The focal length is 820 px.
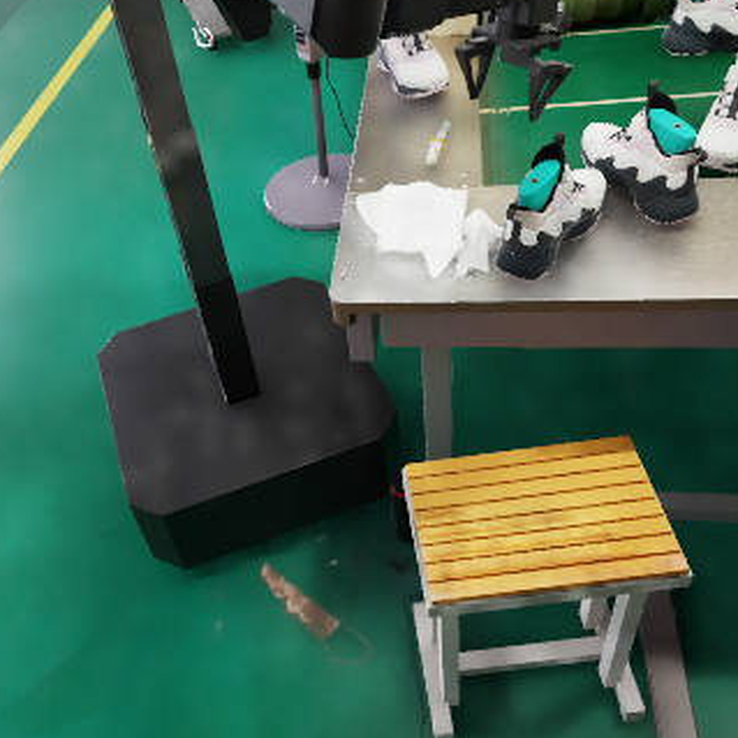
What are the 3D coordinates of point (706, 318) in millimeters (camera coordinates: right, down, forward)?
(496, -78, 1260)

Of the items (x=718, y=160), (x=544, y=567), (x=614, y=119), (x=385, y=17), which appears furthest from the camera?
(x=614, y=119)

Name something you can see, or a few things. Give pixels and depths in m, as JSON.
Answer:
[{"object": "white paper towels", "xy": [422, 230], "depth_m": 1.316}, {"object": "yellow stool", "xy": [519, 537], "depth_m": 1.257}]

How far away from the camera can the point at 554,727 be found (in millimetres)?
1570

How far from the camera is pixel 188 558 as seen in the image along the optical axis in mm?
1774

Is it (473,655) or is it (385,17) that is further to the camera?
(473,655)

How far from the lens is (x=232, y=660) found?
1.692 meters

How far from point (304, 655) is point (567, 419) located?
0.859m

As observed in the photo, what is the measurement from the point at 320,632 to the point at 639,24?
1.507 m

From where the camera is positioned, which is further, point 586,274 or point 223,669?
point 223,669

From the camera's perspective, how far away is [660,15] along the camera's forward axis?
1.831m

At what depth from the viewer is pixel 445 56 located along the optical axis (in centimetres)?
179.0

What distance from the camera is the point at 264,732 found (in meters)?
1.590

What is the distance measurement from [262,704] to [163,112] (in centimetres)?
113.3

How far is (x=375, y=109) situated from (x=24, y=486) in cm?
127.6

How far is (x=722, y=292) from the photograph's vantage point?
119.8cm

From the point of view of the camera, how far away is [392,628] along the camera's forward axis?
172.1cm

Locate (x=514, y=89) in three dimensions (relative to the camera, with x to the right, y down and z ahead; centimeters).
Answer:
(30.0, -58.6, 172.1)
